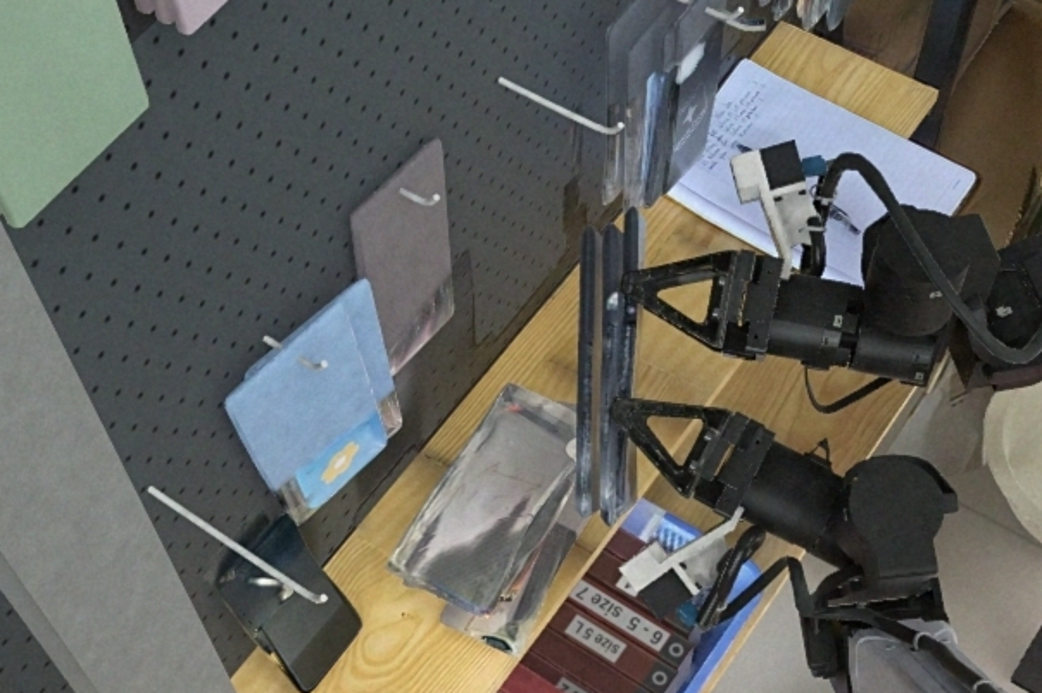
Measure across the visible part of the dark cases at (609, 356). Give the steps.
Physical span ≈ 19.9 cm
Opposite edges: (606, 524), (613, 222)
Span in pixels = √((613 - 606)² + (524 - 222)²) = 302 px
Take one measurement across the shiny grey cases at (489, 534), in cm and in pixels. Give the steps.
Physical span ≈ 20.2 cm
Opposite edges: (444, 625), (558, 401)
Span in pixels = √((558 - 444)² + (625 - 401)²) = 251 px
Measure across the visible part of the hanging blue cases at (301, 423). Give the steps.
Physical span ≈ 12.5 cm
Opposite edges: (253, 463), (386, 355)
Span in pixels = √((386 - 253)² + (463 - 355)²) = 171 px
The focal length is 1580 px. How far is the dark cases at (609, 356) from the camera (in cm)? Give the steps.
Distance = focal length · physical span / span in pixels = 1580 · 19.9 / 302 = 104.1 cm
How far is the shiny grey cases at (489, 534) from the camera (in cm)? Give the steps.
Distance = focal length · physical span / span in pixels = 1580 · 20.2 / 251 = 127.2 cm
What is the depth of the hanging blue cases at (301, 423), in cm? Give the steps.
Distance = focal length · physical span / span in pixels = 1580 · 12.5 / 171 = 115.5 cm
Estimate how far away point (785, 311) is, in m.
1.04
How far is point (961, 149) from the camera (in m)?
1.55
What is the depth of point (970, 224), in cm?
97.2
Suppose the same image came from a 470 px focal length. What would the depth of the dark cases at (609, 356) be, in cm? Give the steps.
Distance = focal length · physical span / span in pixels = 470 · 19.9 / 302 = 31.0 cm
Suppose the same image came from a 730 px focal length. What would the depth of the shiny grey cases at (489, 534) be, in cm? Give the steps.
Distance = focal length · physical span / span in pixels = 730 · 20.2 / 251 = 58.7 cm
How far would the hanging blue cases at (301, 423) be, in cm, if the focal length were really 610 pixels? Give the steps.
Distance = focal length · physical span / span in pixels = 610 · 12.5 / 171 = 44.6 cm
